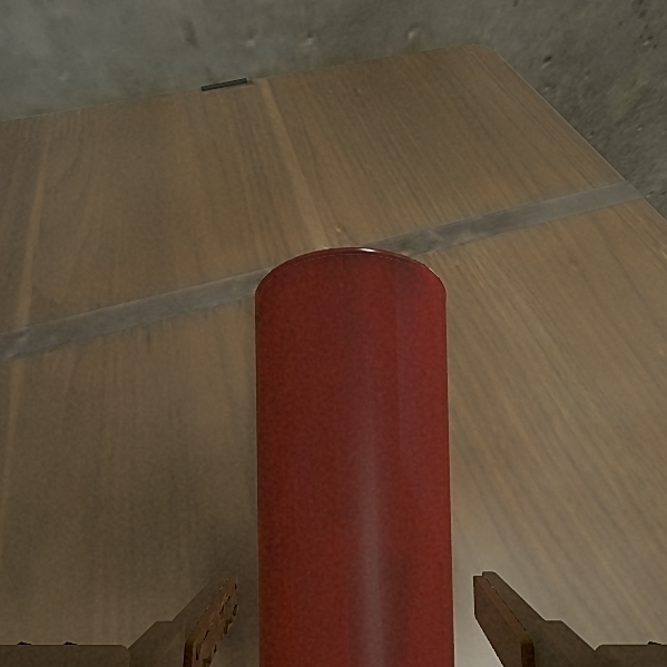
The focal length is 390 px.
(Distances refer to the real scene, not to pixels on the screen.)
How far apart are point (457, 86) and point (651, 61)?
0.30 m

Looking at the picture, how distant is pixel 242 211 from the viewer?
265 millimetres

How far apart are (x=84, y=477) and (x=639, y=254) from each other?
32.3 cm

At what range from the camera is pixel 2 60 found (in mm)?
301

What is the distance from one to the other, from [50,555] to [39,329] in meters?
0.12

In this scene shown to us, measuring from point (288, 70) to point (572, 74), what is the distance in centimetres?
31.6

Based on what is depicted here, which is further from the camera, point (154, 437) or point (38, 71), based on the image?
point (38, 71)

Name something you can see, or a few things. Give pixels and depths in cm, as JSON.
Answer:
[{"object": "red cup", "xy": [381, 608], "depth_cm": 9.6}]

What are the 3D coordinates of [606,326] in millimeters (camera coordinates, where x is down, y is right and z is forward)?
(-3, 149, 206)

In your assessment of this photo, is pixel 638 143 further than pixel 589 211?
Yes

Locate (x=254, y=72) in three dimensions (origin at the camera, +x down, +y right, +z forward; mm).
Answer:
(-223, -66, 349)

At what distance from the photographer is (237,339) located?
0.696ft

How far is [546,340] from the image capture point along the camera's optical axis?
0.666 feet

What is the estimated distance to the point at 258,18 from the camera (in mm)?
319

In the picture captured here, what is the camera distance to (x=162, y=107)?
33.3cm

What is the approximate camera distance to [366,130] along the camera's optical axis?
307 millimetres

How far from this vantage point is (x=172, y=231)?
25.7 centimetres

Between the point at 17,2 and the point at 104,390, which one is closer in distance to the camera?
the point at 104,390
